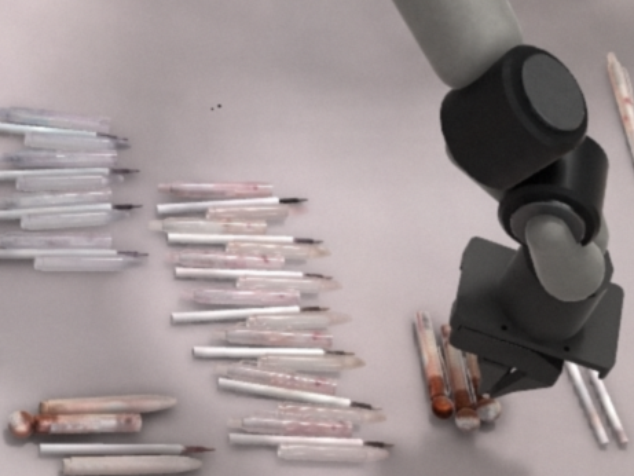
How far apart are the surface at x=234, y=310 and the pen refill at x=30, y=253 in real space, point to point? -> Measured point to point, the surface at x=234, y=310 and the pen refill at x=30, y=253 are 0.5 feet apart.
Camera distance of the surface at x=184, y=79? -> The depth at the surface at x=184, y=79 is 4.6 feet.
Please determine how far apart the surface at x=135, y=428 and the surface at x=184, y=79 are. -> The 3D distance between the surface at x=135, y=428 and the surface at x=184, y=79 comes to 1.0 feet.
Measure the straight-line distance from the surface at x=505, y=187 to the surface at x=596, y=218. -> The real-world distance between the surface at x=505, y=187 and the surface at x=596, y=218 is approximately 0.2 feet.
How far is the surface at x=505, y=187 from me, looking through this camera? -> The surface at x=505, y=187 appears at a camera distance of 3.5 feet.
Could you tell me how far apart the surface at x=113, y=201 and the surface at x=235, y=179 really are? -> Going straight from the surface at x=113, y=201 to the surface at x=235, y=179 covers 0.3 feet.
